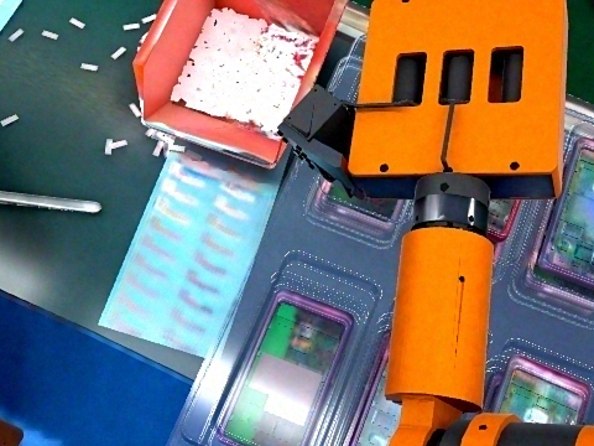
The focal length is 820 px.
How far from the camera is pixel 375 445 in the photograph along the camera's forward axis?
57.1 centimetres

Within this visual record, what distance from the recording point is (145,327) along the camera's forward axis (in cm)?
63.7

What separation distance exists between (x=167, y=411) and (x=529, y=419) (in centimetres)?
82.8

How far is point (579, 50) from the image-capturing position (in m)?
0.747

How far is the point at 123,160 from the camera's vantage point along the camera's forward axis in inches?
27.13

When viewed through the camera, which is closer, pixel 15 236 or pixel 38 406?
pixel 15 236

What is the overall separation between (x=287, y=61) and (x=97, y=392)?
0.787 meters

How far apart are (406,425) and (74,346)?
3.379ft

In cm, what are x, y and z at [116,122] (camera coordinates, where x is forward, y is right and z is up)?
(70.2, -15.3, 8.6)

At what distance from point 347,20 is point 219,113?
0.153 m

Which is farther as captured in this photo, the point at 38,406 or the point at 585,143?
the point at 38,406

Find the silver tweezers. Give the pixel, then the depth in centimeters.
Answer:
[16,201], 66.7 centimeters

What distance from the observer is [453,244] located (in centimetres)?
42.0

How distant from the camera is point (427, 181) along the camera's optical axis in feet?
1.463

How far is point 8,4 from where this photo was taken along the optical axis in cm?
73.9

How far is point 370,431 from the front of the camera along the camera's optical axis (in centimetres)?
57.4

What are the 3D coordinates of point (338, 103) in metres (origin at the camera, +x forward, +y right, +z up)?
(0.475, 0.024, 0.070)

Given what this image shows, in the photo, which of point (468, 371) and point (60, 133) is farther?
point (60, 133)
